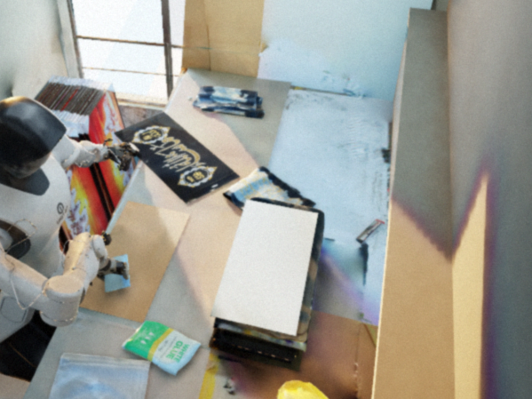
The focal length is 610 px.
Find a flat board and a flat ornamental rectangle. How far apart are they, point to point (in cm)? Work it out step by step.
Flat board: pixel (268, 300), depth ≈ 196.9 cm
Flat ornamental rectangle: pixel (163, 153), depth ≈ 277.8 cm
Gap in the image plane ≈ 61.1 cm
Depth gap = 277.8 - 196.9 = 80.9 cm
Total distance = √(gap in the image plane² + depth gap²) = √(61.1² + 80.9²) = 101.4 cm
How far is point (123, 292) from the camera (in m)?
2.19
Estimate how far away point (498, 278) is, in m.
1.16
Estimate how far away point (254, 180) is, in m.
2.61
